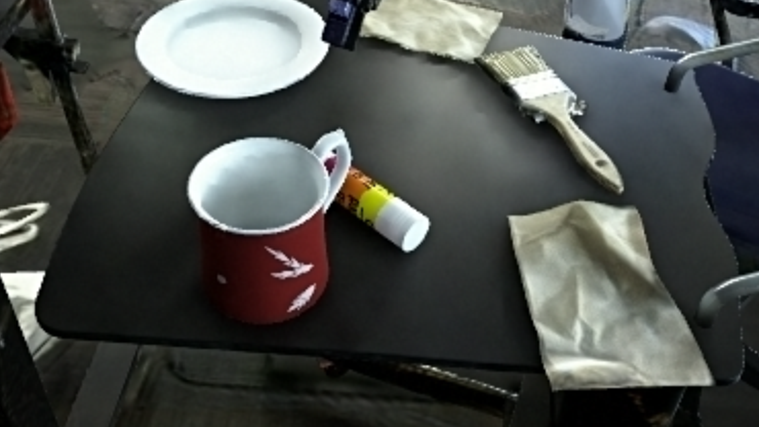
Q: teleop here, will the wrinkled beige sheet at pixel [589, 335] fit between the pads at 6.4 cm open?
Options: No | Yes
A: No
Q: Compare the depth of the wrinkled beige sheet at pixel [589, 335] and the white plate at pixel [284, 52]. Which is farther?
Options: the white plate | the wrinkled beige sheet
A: the white plate
